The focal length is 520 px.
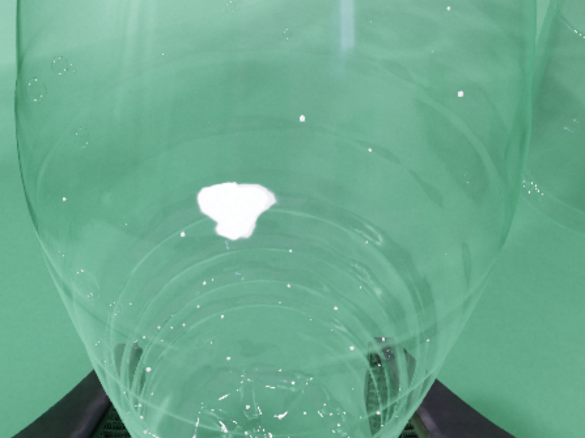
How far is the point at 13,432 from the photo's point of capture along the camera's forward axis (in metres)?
0.15

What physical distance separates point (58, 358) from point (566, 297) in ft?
0.58

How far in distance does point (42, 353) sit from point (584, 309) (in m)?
0.19

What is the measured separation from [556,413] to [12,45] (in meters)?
0.33

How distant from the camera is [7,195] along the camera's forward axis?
21.5 cm

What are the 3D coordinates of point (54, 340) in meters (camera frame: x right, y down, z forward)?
(-0.079, 0.041, 0.168)

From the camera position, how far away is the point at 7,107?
0.852ft

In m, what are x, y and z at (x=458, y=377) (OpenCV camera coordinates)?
(0.053, 0.051, 0.167)

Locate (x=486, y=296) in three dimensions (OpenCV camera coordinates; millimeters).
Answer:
(70, 28, 190)

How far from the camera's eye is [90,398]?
0.10m

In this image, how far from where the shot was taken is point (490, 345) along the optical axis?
0.18 m

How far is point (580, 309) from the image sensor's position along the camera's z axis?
188mm

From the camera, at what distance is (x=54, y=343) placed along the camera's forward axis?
0.549 feet

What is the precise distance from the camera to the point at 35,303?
178mm

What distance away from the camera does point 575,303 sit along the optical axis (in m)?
0.19
